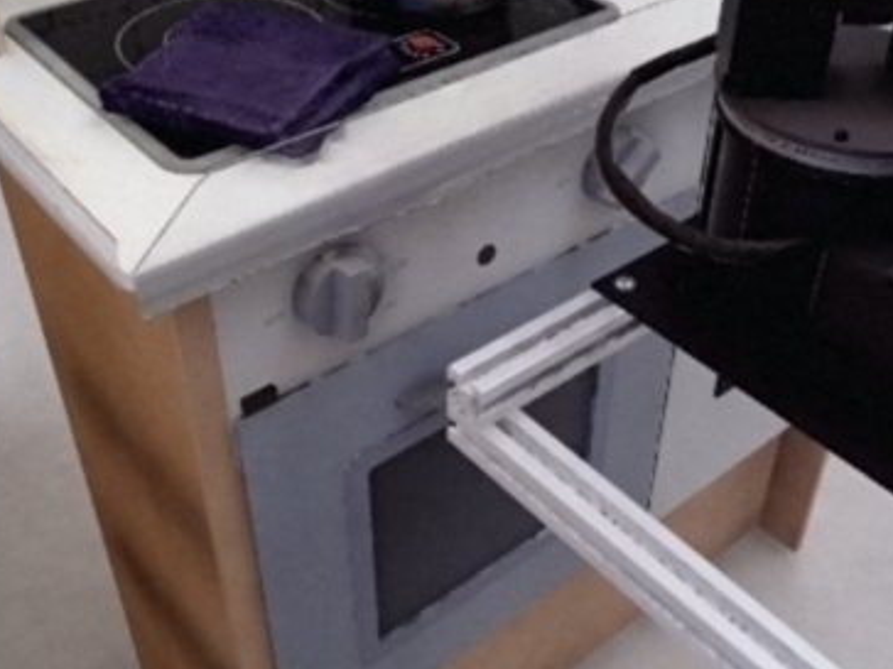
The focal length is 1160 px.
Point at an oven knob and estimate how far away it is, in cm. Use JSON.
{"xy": [329, 297], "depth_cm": 53.6}
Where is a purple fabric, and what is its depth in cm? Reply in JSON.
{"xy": [295, 57], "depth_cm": 56.7}
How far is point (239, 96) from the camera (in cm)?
53.7
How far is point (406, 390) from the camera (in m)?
0.625
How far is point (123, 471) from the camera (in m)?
0.770
